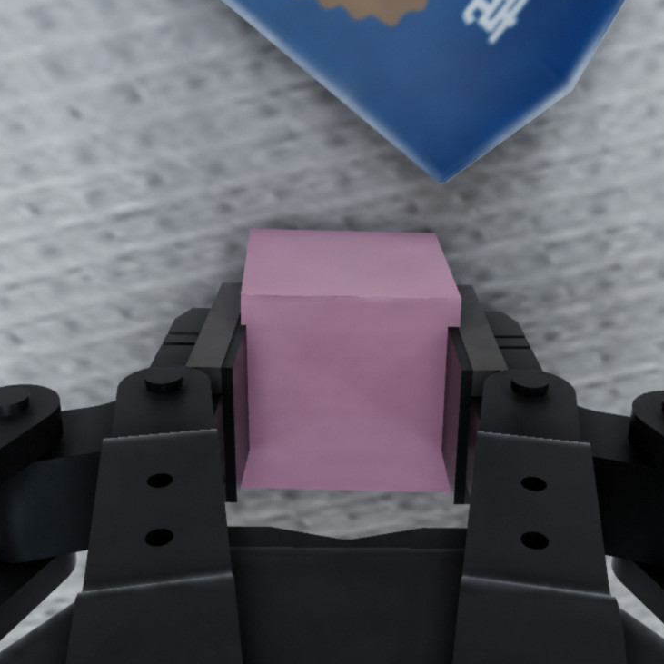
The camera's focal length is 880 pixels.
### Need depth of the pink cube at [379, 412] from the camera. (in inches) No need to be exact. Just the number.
6

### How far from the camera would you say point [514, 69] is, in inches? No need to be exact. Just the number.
4

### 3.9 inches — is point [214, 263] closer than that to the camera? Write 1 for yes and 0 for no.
0

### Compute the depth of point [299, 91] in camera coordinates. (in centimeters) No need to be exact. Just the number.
15

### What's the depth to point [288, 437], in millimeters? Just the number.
146

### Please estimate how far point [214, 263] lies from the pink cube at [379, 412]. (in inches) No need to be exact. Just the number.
2

